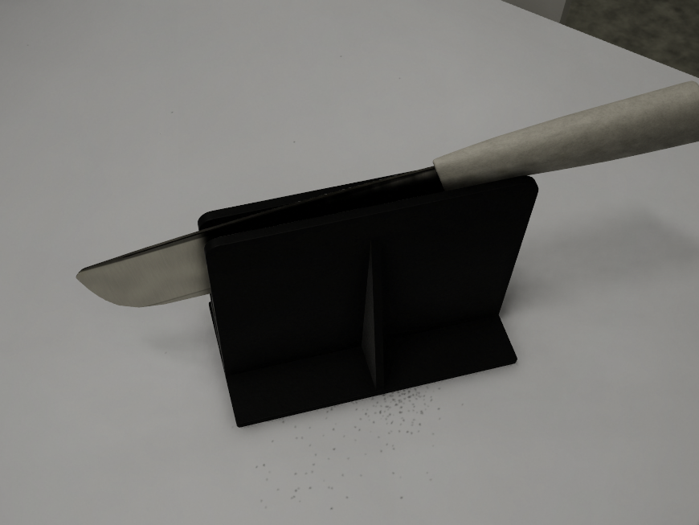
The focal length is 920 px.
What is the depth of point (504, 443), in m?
0.485
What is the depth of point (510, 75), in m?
0.631
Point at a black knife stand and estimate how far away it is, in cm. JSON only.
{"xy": [429, 310], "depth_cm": 49.7}
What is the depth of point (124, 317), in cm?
52.6
